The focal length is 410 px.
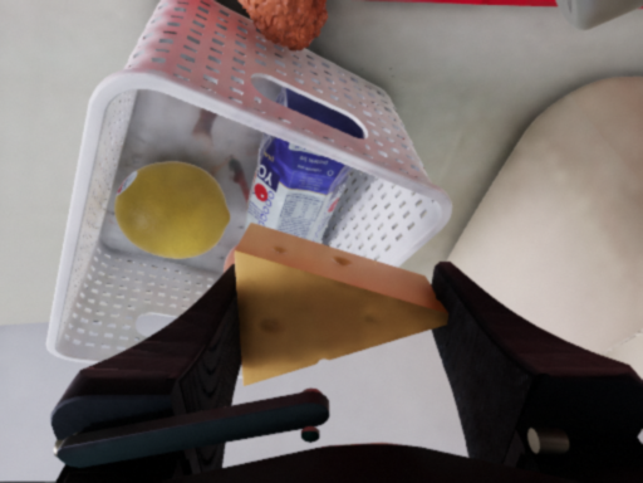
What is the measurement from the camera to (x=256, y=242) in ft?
0.44

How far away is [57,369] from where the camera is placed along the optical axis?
0.36m

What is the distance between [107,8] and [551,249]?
0.826 ft

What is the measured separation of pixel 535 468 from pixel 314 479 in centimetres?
5.3

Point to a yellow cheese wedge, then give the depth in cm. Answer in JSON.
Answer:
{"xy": [318, 316], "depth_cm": 13.0}

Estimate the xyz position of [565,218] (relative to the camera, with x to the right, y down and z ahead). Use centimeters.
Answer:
(12.9, -1.2, 21.7)

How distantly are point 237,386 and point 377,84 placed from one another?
10.55 inches

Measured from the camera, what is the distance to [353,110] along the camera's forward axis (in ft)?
0.62

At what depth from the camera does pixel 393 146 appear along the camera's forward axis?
188 millimetres

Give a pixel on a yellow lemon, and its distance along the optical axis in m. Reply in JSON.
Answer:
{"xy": [195, 208], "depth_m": 0.223}

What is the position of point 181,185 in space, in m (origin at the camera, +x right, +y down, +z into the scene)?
(-0.075, -0.030, 0.222)

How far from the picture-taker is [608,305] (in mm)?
187

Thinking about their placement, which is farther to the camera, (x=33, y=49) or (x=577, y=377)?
(x=33, y=49)

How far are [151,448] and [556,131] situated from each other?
0.832ft

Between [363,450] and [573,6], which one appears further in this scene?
[573,6]

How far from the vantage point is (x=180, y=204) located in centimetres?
21.9

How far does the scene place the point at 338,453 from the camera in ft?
0.20

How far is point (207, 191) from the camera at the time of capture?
0.23 m

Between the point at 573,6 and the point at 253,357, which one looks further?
the point at 573,6
